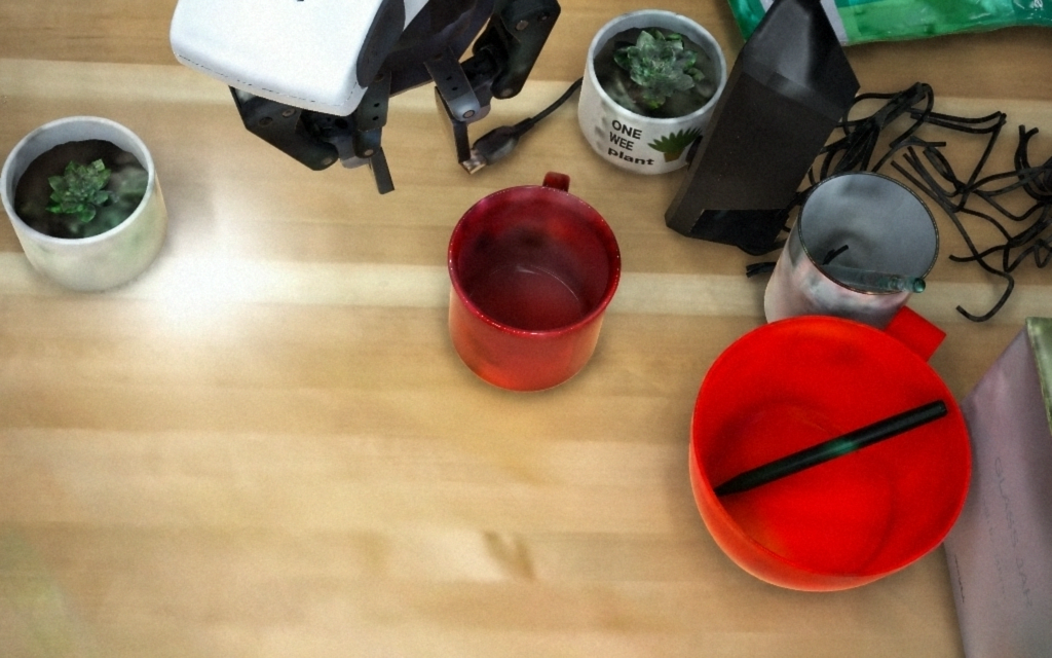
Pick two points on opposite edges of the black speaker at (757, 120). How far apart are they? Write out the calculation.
Real span ≈ 6.1 cm
Edge pixels: (718, 99), (818, 154)
Span in pixels = √((818 - 718)² + (154 - 99)²) = 114 px
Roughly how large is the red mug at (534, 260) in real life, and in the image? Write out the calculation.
Real span ≈ 11.0 cm
Edge pixels: (532, 185), (538, 391)
Span in pixels = √((538 - 532)² + (391 - 185)²) = 206 px
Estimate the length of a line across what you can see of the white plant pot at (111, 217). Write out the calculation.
Real span ≈ 9.5 cm
Edge pixels: (57, 119), (113, 287)
Span in pixels = √((113 - 57)² + (287 - 119)²) = 177 px
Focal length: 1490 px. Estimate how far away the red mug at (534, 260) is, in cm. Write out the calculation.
Distance = focal length · real span / span in pixels = 1490 · 11.0 / 206 = 79.6 cm
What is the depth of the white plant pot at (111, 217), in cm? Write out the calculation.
Distance = focal length · real span / span in pixels = 1490 · 9.5 / 177 = 80.0 cm
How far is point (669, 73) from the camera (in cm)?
84.2
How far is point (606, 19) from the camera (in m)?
0.928
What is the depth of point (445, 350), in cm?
81.6
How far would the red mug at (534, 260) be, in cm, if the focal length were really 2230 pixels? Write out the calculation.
Distance = focal length · real span / span in pixels = 2230 · 11.0 / 206 = 119.1 cm
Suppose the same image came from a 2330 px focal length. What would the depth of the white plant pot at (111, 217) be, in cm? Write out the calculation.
Distance = focal length · real span / span in pixels = 2330 · 9.5 / 177 = 125.1 cm
